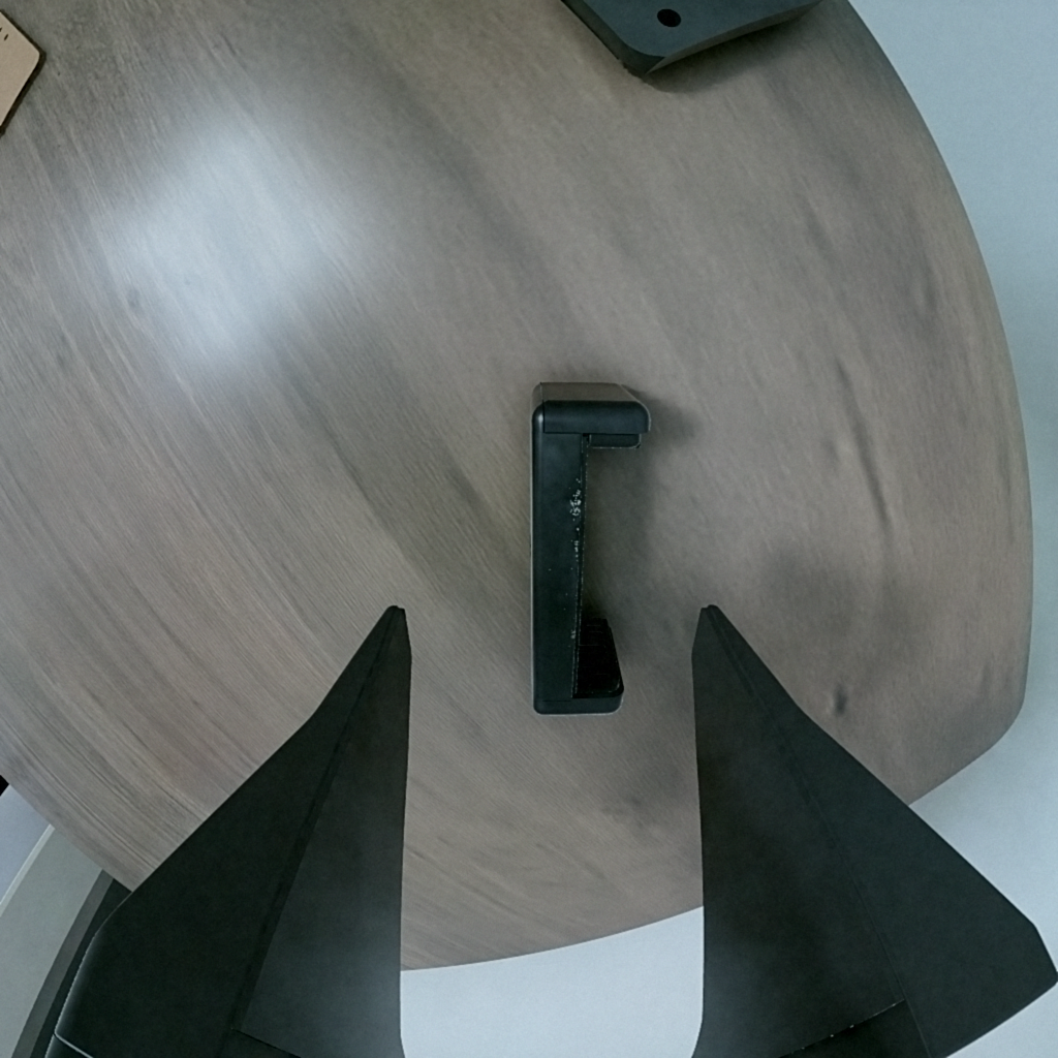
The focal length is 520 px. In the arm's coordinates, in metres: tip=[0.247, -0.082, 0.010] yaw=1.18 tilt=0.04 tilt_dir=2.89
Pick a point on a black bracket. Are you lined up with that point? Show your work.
Black bracket: at (584, 687)
Where the gripper would land: (549, 565)
Error right in the picture ≈ 0.009 m
Error up in the picture ≈ -0.036 m
Picture right, in the arm's axes = (cos(yaw), sin(yaw)) = (cos(1.18), sin(1.18)) = (0.381, 0.925)
Picture up, in the arm's axes = (-sin(yaw), cos(yaw)) = (-0.925, 0.381)
Move = error right * picture right + error up * picture up = 0.009 * (0.381, 0.925) + (-0.036) * (-0.925, 0.381) = (0.037, -0.005) m
Target = tip + move = (0.247, -0.082) + (0.037, -0.005) = (0.284, -0.087) m
Length of the move = sqrt(0.037^2 + (-0.005)^2) = 0.037 m
Lined up (within 0.02 m)? 0.037 >= 0.02, so no
